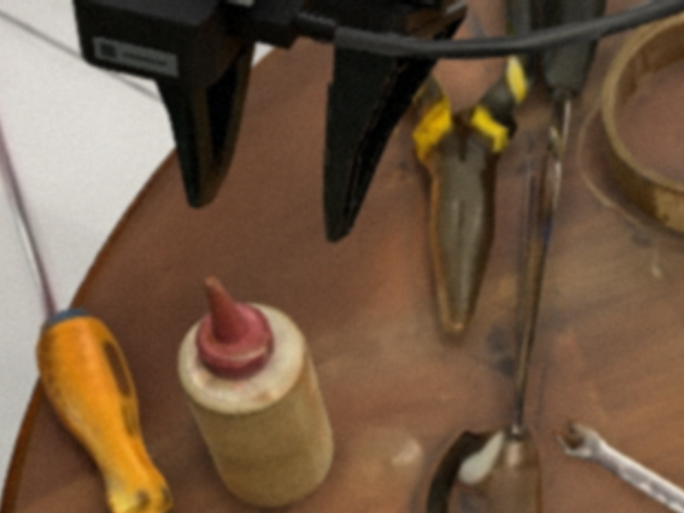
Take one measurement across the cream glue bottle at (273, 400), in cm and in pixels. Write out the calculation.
Actual size: about 4.2 cm
Endpoints: (198, 426), (318, 386)
Size in pixels = sqrt((318 - 198)^2 + (426 - 386)^2) = 126 px
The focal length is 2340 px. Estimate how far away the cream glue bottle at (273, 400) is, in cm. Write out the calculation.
Distance = focal length * actual size / size in pixels = 2340 * 4.2 / 126 = 78.0 cm
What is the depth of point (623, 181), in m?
0.850
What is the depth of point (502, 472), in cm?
81.4
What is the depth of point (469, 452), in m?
0.817
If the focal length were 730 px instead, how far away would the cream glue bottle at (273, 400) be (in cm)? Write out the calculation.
Distance = focal length * actual size / size in pixels = 730 * 4.2 / 126 = 24.3 cm
